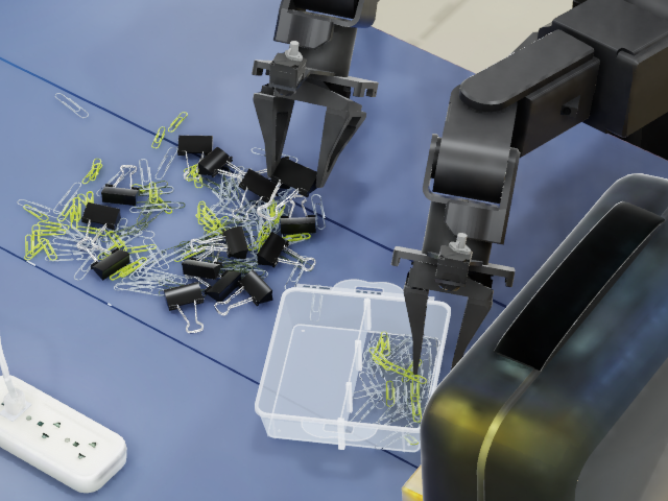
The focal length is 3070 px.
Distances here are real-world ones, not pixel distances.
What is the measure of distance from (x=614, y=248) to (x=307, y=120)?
2.371 feet

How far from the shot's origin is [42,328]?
2.72 m

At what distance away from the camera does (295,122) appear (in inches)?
114.49

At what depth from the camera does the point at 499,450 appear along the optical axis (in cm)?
213.3

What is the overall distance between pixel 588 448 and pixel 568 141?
783 millimetres

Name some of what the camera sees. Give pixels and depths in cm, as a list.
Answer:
- white power strip (77, 457): 258.3 cm
- black binder clip (292, 174): 275.3 cm
- clear plastic divided box (332, 325): 270.8 cm
- white plug (16, 405): 260.9 cm

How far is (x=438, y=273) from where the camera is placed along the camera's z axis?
2.48 metres

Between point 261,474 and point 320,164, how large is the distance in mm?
305

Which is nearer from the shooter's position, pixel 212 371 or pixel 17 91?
pixel 212 371

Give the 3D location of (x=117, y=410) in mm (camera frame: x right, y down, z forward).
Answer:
(-187, 138, 2648)

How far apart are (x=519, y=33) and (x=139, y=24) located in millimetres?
1208

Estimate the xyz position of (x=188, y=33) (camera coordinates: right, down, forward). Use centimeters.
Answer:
(-14.2, -21.2, 300.6)

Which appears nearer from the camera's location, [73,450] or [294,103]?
[73,450]

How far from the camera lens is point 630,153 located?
2864mm

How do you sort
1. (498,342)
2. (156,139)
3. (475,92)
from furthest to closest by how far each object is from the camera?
(156,139) > (475,92) > (498,342)

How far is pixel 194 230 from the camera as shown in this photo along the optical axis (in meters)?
2.81

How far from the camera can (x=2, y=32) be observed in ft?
9.89

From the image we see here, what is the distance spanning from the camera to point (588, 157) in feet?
9.39
